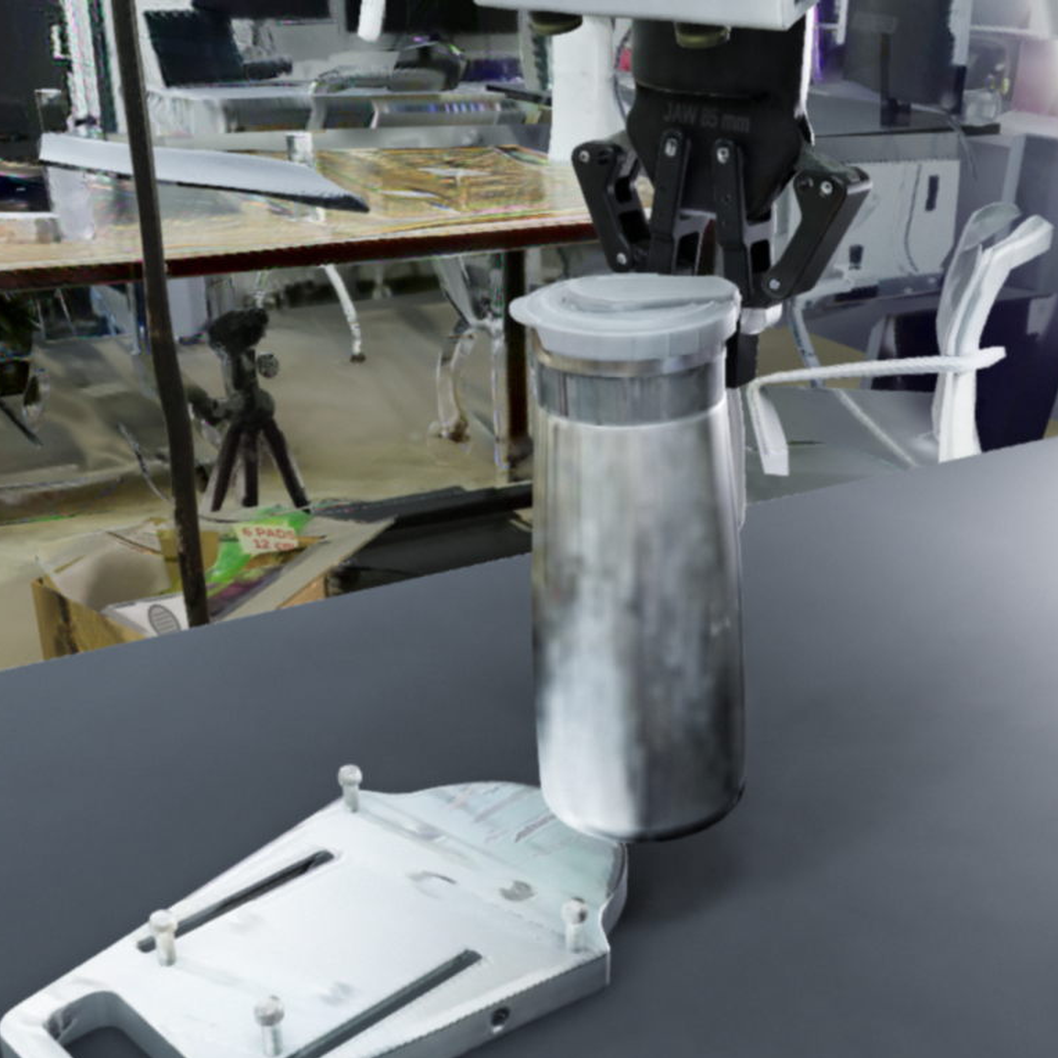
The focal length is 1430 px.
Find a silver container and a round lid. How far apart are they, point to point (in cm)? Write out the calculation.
Silver container: at (606, 433), depth: about 55.9 cm
Round lid: at (700, 302), depth: about 56.9 cm
Offset in the image plane: about 6.4 cm
Depth offset = 56.9 - 55.9 = 1.0 cm
Straight-line distance = sqrt(offset in the image plane^2 + depth offset^2) = sqrt(6.4^2 + 1.0^2) = 6.5 cm
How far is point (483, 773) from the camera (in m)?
0.802
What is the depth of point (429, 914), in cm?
65.2
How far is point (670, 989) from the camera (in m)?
0.638
